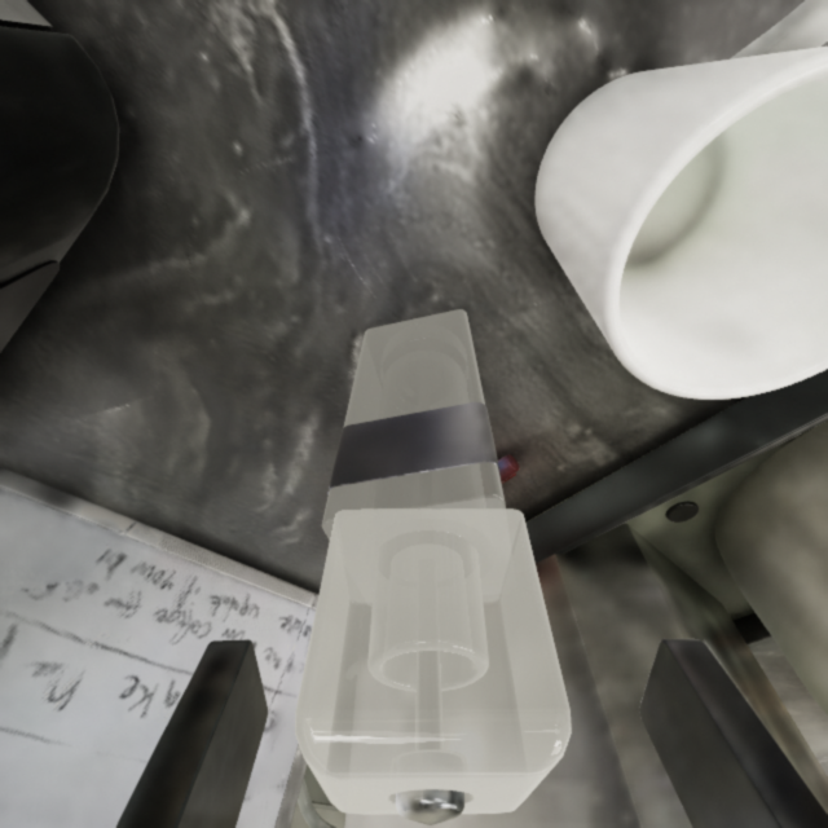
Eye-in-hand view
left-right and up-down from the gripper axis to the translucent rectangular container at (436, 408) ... 1 millimeter left; 27 millimeters up
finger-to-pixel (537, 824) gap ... 156 millimeters
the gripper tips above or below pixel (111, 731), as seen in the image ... above
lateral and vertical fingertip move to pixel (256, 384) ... 85 millimeters left; 10 millimeters up
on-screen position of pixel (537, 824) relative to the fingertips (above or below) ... below
